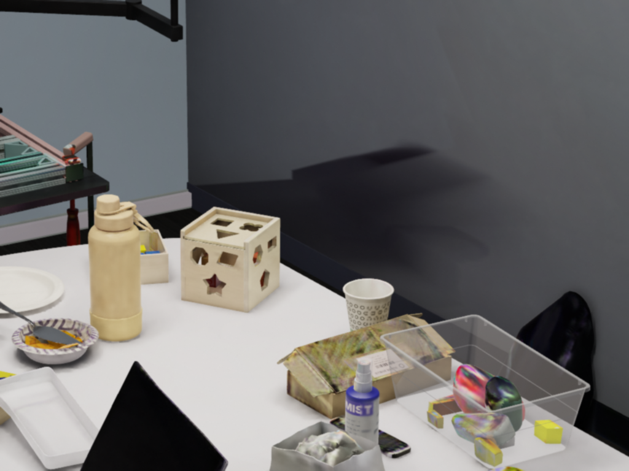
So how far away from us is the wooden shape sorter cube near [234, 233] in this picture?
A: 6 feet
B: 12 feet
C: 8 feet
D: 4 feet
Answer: B
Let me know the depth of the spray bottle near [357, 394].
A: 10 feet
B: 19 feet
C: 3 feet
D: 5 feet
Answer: A
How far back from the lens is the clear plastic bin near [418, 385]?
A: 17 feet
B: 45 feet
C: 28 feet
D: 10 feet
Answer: D
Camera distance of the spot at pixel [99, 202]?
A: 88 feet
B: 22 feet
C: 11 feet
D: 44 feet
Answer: C
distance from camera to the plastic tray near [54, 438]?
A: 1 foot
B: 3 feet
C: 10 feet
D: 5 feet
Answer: C
